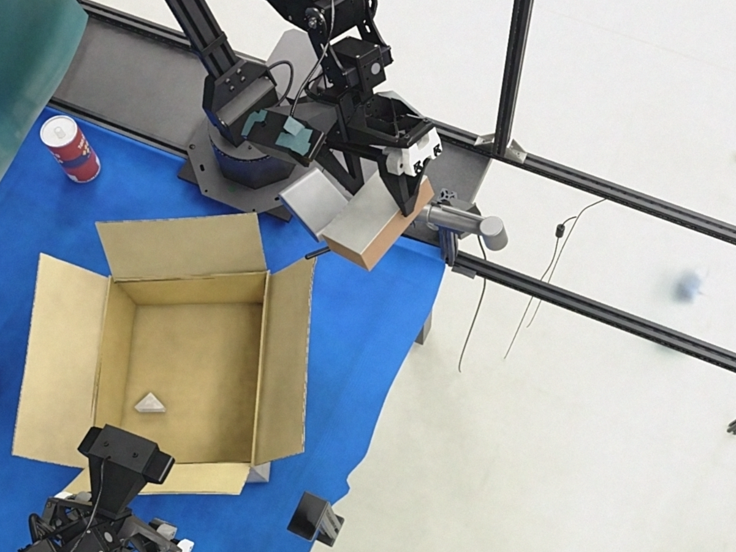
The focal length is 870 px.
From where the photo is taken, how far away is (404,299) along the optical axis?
123.3 centimetres

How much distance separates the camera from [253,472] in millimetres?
1060

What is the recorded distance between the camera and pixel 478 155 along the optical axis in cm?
132.4

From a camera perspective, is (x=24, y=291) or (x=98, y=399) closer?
(x=98, y=399)

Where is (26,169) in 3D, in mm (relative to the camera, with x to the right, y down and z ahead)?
(-525, -164, 1345)

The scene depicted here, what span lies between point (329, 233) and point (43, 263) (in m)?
0.40

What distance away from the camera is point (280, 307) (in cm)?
110.1

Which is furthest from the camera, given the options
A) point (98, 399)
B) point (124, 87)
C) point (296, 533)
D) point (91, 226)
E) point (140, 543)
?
point (124, 87)

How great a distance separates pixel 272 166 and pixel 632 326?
1.798 ft

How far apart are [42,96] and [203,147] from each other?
276 millimetres

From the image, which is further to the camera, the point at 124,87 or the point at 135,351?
the point at 124,87

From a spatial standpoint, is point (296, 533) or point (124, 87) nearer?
point (296, 533)

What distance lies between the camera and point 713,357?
3.812 feet

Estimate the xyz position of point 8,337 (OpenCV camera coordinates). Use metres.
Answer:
(-0.508, 0.088, 1.236)

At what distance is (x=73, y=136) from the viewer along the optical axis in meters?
1.24

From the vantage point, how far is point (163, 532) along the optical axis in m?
0.87

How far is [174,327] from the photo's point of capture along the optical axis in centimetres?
122.5

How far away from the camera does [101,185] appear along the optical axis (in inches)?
52.29

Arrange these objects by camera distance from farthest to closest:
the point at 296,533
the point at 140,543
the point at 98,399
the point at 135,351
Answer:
1. the point at 135,351
2. the point at 98,399
3. the point at 296,533
4. the point at 140,543

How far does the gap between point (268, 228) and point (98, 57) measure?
0.43m

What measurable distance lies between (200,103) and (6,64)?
28.7 cm

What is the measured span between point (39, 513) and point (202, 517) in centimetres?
21.4

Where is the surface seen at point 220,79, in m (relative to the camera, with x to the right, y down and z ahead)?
(-0.192, -0.256, 1.140)
